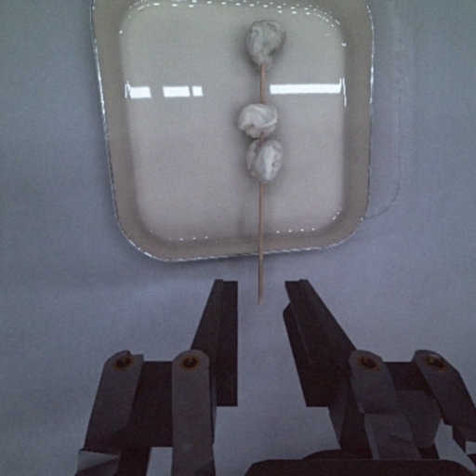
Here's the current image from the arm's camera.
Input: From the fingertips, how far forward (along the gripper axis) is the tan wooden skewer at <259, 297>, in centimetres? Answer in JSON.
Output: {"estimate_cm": 1.6}
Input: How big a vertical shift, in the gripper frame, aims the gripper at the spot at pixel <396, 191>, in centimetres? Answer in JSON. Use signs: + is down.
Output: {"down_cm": -4.6}
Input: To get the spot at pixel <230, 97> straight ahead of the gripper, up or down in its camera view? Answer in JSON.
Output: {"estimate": "up"}
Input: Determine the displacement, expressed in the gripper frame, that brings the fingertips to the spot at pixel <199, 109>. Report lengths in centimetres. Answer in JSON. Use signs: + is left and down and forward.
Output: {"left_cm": 3.5, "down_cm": -9.7, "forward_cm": 5.0}
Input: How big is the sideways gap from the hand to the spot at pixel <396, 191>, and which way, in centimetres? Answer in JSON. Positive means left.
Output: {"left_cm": -10.1}
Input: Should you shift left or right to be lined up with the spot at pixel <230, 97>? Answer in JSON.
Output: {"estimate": "left"}
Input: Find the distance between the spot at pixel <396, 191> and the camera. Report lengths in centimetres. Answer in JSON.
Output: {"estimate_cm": 18.9}
